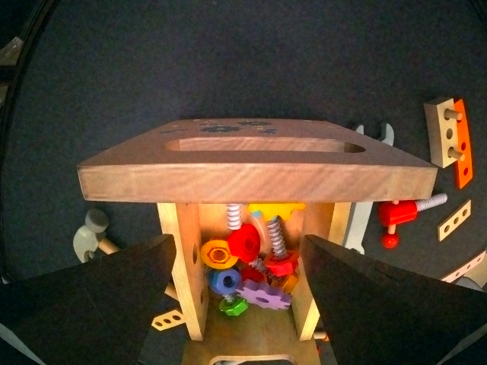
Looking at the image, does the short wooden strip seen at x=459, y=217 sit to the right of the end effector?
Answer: yes
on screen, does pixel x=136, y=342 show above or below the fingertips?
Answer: below
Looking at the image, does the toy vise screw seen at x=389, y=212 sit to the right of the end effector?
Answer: yes
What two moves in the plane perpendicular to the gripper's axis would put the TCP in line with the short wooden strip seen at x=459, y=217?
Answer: right 30.2 cm / down 6.5 cm
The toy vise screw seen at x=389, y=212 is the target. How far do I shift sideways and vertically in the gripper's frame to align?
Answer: right 14.3 cm / down 3.9 cm
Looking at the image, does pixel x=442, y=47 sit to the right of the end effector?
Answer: yes
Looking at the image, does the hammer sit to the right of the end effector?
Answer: no
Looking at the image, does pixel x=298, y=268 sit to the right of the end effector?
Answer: yes
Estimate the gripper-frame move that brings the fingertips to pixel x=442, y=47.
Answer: right 21.4 cm / up 13.8 cm / forward 10.9 cm
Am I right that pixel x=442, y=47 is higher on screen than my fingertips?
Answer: yes
